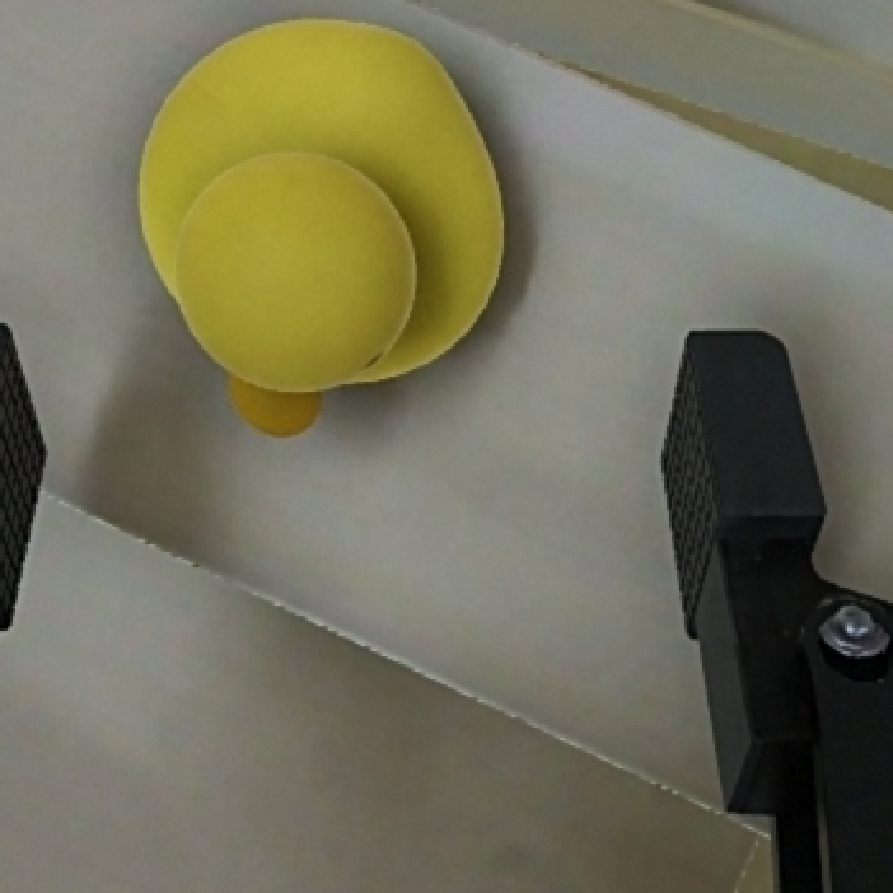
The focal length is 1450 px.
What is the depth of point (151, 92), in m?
0.154
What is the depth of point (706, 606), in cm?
11.2
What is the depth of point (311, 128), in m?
0.132
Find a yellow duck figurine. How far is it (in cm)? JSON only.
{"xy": [255, 220], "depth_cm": 11.7}
